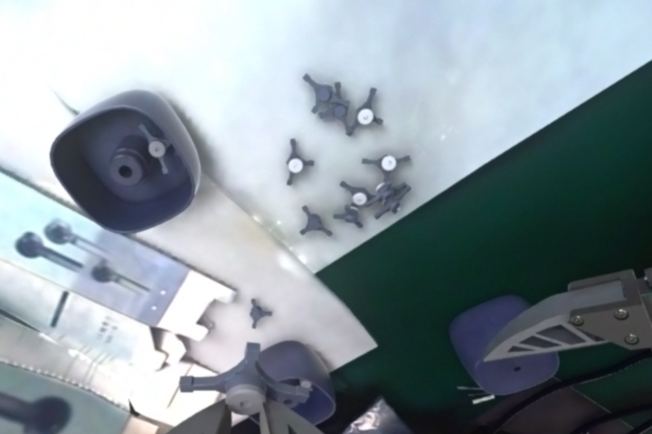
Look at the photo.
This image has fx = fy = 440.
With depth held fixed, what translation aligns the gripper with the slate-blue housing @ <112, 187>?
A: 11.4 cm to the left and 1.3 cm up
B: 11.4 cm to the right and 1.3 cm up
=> A
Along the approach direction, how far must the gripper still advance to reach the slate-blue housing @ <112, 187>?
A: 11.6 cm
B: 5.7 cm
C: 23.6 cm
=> C
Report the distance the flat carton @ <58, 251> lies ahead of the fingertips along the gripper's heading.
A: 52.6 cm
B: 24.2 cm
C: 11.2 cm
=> B
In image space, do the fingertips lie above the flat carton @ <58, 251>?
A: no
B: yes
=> A
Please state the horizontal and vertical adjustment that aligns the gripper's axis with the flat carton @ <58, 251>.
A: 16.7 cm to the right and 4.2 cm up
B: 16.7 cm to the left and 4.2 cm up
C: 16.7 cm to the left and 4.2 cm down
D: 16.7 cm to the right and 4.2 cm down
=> C
